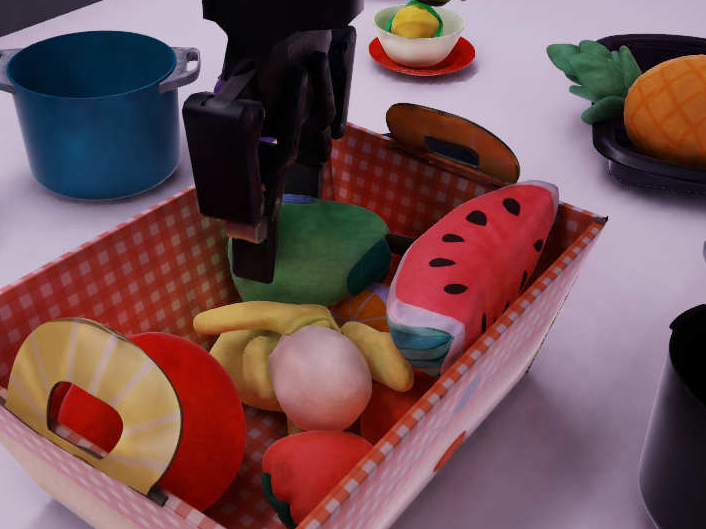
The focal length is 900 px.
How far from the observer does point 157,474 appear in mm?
297

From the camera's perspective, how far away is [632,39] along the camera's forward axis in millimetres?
806

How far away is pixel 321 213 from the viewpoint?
44.5cm

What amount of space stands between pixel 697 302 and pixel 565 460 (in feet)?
0.541

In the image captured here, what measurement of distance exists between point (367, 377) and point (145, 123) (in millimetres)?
291

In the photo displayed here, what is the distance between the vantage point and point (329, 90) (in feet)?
1.426

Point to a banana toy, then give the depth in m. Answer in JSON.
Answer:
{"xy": [263, 350], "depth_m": 0.423}

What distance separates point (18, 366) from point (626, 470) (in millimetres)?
287

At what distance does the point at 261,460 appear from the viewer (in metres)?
0.430

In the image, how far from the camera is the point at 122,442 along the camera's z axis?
0.304m

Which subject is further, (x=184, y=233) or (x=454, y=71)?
(x=454, y=71)

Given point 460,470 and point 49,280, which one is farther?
point 460,470

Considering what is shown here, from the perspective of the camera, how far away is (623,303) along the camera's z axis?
1.801ft

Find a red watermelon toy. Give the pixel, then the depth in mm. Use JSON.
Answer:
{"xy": [457, 274], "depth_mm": 397}

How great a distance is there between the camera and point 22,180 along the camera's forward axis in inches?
25.43

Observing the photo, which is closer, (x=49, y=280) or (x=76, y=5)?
(x=49, y=280)

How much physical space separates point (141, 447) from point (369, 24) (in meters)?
0.674

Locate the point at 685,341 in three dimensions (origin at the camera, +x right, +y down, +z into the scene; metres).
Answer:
(0.151, 0.035, 0.412)

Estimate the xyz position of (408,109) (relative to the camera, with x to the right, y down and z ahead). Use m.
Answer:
(0.029, -0.080, 0.469)
